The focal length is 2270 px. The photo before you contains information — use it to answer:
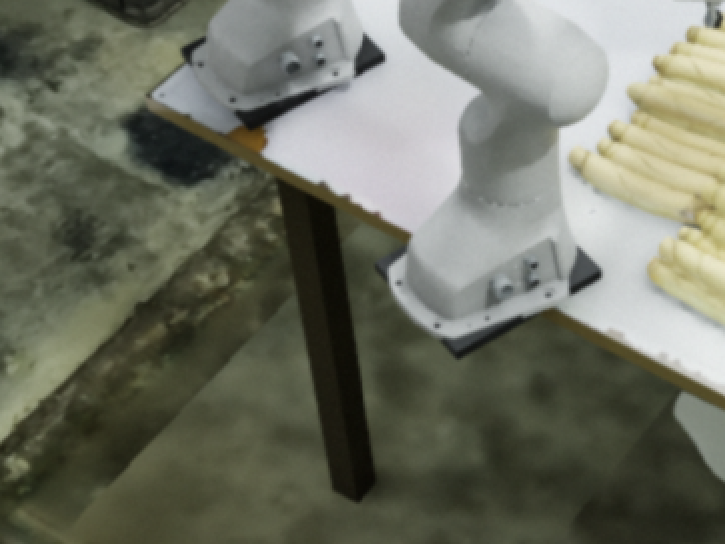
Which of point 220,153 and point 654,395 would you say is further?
point 220,153

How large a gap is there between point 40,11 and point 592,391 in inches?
54.95

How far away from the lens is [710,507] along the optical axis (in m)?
3.441

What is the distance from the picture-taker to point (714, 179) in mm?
2675

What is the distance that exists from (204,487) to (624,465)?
2.157ft

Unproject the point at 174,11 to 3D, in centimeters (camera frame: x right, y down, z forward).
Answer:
(-35.2, -48.9, 430.6)

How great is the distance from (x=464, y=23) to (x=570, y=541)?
127.8cm

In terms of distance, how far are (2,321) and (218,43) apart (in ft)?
3.742

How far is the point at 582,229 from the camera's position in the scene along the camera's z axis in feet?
8.785

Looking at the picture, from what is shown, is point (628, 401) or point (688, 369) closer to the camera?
point (688, 369)

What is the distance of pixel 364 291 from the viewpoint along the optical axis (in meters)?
3.800

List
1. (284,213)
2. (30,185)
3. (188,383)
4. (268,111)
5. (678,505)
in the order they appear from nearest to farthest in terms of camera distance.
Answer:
(268,111), (284,213), (678,505), (188,383), (30,185)

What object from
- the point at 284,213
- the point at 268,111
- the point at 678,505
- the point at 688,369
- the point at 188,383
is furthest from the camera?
the point at 188,383

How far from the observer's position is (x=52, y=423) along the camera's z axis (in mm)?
3682

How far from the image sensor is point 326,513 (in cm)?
350.8

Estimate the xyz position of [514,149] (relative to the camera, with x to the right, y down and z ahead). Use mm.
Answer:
(162, -131, 2432)

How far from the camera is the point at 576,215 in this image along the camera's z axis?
2693 mm

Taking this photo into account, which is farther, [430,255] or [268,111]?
[268,111]

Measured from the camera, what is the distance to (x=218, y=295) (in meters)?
3.827

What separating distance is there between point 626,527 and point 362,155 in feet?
3.027

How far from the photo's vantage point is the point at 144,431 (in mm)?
3651

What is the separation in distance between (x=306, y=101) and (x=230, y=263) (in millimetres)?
1043

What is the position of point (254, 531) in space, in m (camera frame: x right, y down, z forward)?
(-0.166, 0.399, 3.500)
